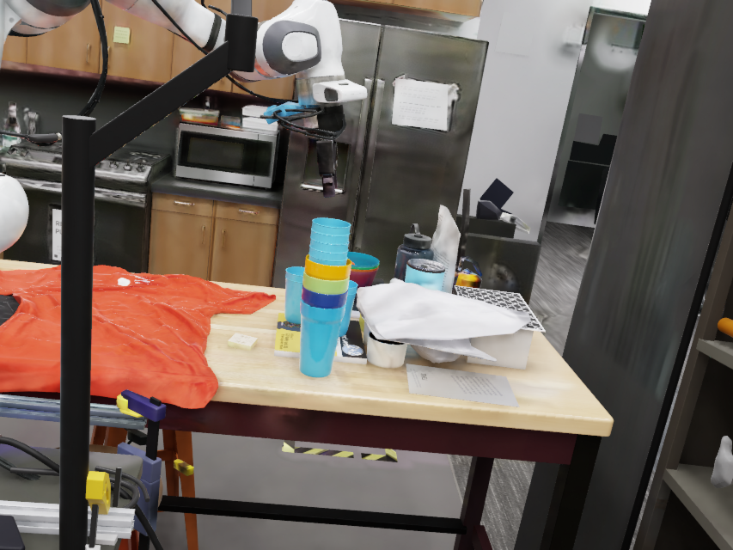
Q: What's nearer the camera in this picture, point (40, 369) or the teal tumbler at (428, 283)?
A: point (40, 369)
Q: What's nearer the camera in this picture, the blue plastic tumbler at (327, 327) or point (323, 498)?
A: blue plastic tumbler at (327, 327)
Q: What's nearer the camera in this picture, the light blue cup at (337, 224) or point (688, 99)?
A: light blue cup at (337, 224)
